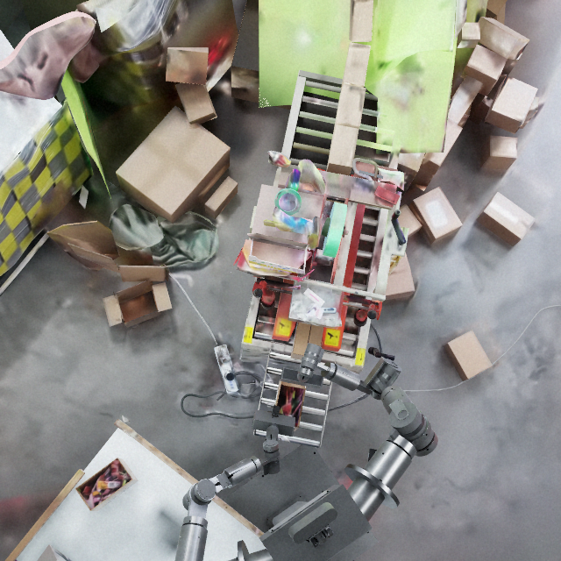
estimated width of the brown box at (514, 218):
0.24 meters
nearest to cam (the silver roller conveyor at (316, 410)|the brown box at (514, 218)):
The silver roller conveyor
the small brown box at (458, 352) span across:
0.16 meters
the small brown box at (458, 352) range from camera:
4.48 meters
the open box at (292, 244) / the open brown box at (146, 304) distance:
1.10 meters
